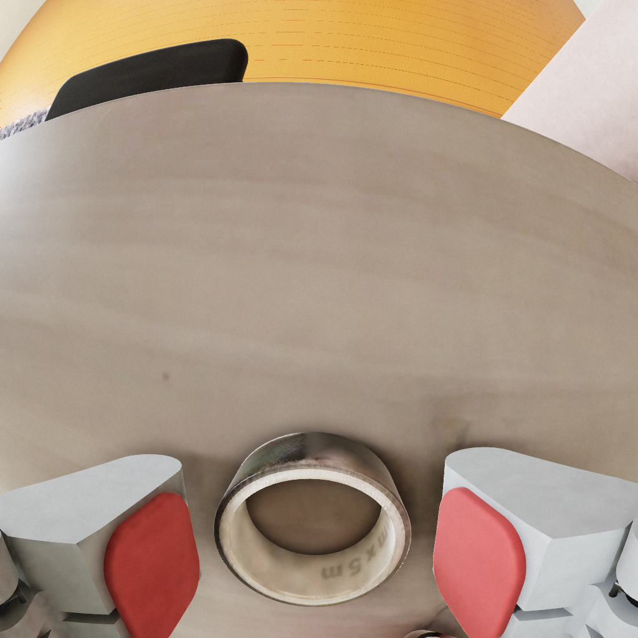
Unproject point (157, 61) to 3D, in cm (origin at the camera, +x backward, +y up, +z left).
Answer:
(-37.5, 46.1, 28.9)

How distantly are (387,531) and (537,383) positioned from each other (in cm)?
6.1

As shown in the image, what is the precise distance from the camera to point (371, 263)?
0.078 meters

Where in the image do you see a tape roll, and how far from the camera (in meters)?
[293, 451], 0.065 meters

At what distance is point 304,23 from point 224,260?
1.334m

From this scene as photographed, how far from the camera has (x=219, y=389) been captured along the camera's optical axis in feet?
0.257

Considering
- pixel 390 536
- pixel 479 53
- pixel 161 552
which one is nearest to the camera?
pixel 161 552

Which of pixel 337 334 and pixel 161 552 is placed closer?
pixel 161 552

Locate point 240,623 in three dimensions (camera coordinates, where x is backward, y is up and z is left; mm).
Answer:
(-78, -118, 30)

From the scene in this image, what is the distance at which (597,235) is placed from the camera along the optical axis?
78 mm

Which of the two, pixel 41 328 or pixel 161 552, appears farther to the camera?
pixel 41 328

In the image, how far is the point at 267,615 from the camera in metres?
0.078

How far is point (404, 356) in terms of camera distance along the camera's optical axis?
0.078m

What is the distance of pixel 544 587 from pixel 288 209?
0.097 m

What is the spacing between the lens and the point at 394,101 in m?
0.079

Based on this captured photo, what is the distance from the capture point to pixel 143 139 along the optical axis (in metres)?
0.079

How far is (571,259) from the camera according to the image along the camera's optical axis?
0.078m

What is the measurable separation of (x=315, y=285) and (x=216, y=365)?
0.033 meters
